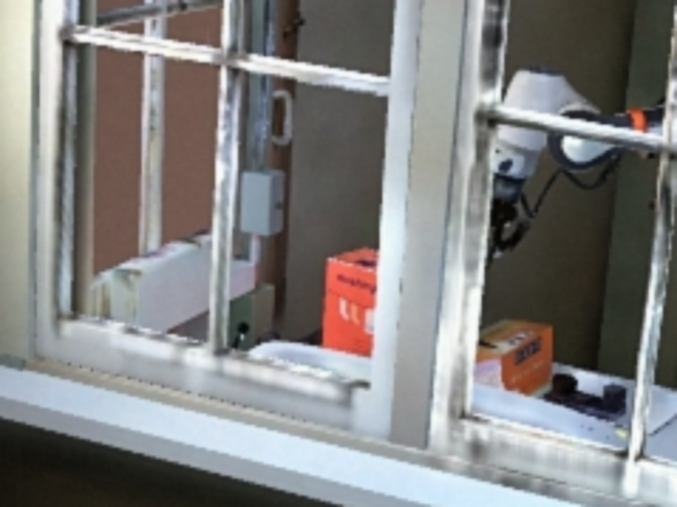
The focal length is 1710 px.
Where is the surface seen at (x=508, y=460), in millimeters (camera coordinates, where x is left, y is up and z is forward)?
(-227, -277, 2284)

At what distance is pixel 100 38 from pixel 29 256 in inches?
13.68

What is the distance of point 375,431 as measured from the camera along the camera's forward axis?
2.368 metres

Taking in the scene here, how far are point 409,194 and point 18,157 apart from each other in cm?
60.9

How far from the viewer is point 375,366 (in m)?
2.345

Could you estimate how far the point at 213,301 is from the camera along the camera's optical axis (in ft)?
8.011

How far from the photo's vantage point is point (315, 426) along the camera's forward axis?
240.2cm

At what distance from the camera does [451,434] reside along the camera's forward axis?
2317 millimetres

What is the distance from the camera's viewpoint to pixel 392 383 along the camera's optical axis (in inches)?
92.07

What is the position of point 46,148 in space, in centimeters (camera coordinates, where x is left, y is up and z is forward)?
(41.1, 14.9, 251.4)

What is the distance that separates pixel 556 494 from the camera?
7.377 ft

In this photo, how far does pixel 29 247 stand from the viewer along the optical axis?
2.552 metres

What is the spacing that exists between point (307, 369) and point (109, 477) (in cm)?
35.6

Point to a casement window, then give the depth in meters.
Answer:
(281, 228), 2.384 meters
